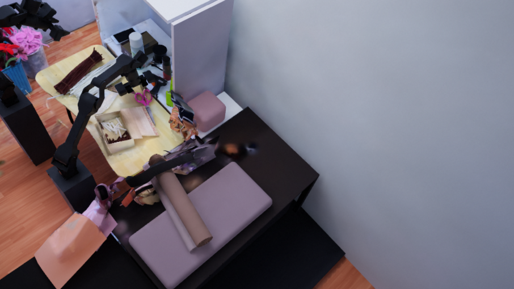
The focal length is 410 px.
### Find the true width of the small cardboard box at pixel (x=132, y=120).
0.24 m.

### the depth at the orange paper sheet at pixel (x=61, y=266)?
1.64 m.

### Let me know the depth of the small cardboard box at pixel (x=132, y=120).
1.97 m.

